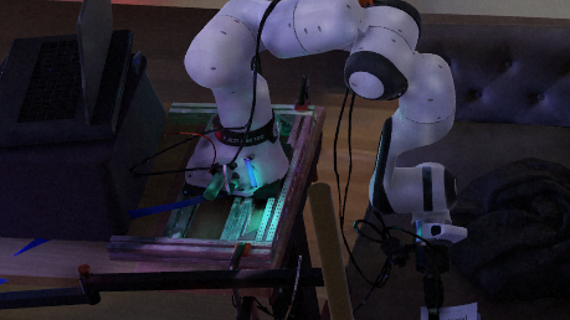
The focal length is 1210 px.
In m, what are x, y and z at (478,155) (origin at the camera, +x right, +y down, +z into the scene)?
(0.502, -0.011, 3.115)

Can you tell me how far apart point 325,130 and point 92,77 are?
174.0 cm

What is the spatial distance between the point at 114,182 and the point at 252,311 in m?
0.389

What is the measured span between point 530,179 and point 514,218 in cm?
10.0

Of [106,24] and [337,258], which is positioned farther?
[106,24]

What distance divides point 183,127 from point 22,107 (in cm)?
44.0

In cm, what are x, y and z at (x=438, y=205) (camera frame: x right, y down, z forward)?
(32.0, 9.4, 250.3)

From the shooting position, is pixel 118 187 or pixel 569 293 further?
pixel 569 293

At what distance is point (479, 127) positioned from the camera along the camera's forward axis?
3236 millimetres

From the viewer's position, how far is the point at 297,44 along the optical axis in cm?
227.8

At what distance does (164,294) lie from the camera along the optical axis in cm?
360.0

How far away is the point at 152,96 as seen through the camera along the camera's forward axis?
2784 millimetres

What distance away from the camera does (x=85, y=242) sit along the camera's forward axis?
2.586 metres

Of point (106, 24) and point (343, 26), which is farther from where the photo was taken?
point (106, 24)

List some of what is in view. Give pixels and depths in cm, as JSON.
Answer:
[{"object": "dark grey blanket", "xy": [539, 216], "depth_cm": 273.7}, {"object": "laptop", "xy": [58, 99], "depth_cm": 255.4}]

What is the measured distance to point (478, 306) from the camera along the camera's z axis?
2746mm

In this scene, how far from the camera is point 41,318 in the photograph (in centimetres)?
359.1

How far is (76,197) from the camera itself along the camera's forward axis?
252.1 cm
